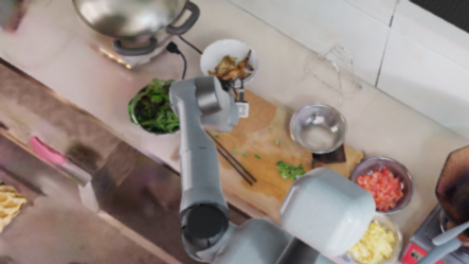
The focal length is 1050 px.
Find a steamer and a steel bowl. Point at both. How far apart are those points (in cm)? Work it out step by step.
Steamer: at (148, 40), depth ≈ 299.3 cm
Steel bowl: at (308, 120), depth ≈ 305.4 cm
Offset in the image plane ≈ 51.2 cm
Depth offset = 305.4 − 299.3 = 6.1 cm
Total distance = √(offset in the image plane² + depth offset²) = √(51.2² + 6.1²) = 51.6 cm
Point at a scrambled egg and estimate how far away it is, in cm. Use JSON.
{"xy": [376, 258], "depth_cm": 284.7}
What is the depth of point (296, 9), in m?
3.123
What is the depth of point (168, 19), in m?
2.989
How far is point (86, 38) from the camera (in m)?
3.210
